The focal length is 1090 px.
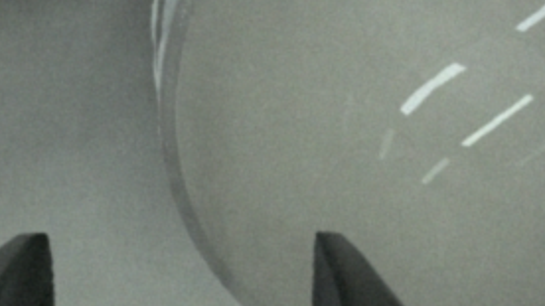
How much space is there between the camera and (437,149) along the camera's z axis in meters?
0.219

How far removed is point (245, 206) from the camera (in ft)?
0.629

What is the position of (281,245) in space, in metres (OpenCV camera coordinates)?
(0.002, 0.017, 0.196)

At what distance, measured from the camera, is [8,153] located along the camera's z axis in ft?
0.812

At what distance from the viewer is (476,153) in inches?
8.67

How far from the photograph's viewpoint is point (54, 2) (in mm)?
235

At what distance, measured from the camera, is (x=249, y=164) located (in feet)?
0.644

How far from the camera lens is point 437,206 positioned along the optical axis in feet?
0.712

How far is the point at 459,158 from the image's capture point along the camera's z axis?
220mm

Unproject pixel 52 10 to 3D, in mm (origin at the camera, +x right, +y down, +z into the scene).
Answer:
(-48, -31, 235)

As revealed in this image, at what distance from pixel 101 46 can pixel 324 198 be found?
0.217 ft

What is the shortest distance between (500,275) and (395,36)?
0.050 meters

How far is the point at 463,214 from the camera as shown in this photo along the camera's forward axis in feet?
0.713

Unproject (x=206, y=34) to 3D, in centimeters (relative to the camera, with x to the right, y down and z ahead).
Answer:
(-1.1, -2.0, 18.2)
